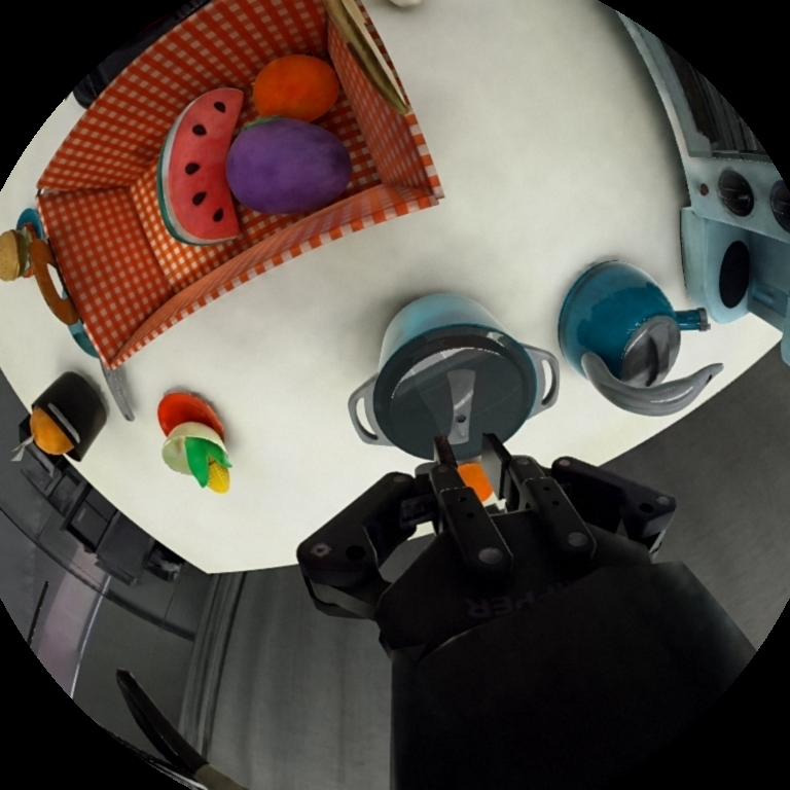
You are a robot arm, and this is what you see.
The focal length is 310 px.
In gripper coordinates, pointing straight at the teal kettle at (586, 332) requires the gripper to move up.
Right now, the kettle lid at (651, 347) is 7.0 inches from the gripper tips.
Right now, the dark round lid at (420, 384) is 1.9 inches from the gripper tips.
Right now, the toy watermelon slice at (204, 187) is 9.5 inches from the gripper tips.
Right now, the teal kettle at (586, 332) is 6.0 inches from the gripper tips.
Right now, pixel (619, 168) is 11.1 inches from the gripper tips.
